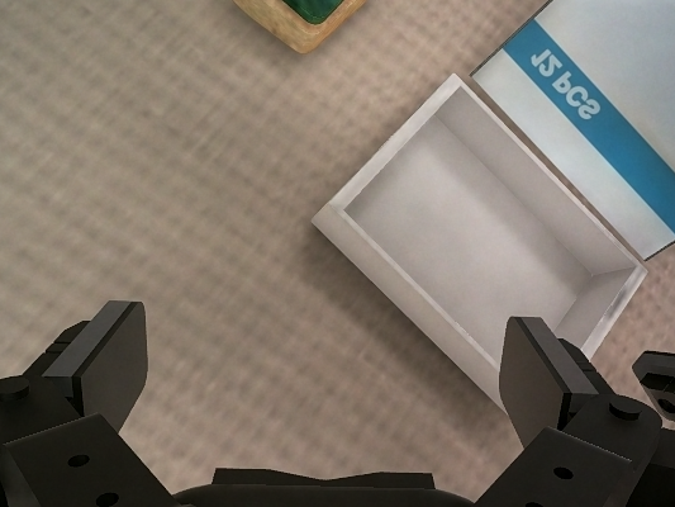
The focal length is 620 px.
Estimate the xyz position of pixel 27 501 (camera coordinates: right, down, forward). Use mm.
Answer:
(-37, 30, 76)

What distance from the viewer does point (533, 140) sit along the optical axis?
0.29 metres

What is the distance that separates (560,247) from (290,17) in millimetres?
178

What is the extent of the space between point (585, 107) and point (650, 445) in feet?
0.70

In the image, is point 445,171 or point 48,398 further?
point 445,171

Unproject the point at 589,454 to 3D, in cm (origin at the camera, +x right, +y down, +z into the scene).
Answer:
(3.4, 2.7, 8.3)

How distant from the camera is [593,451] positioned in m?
0.08

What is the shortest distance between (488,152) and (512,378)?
0.19 m

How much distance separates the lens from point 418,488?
8.5 centimetres

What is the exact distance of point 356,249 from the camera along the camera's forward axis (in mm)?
275

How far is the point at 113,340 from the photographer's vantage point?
0.410 ft

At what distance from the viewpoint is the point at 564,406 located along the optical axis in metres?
0.11

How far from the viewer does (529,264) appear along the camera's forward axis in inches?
12.45

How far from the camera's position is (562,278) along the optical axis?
32.0 centimetres

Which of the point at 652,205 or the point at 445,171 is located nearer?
the point at 652,205

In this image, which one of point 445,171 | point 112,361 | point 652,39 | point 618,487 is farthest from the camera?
point 445,171

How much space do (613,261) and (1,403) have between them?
0.28 m
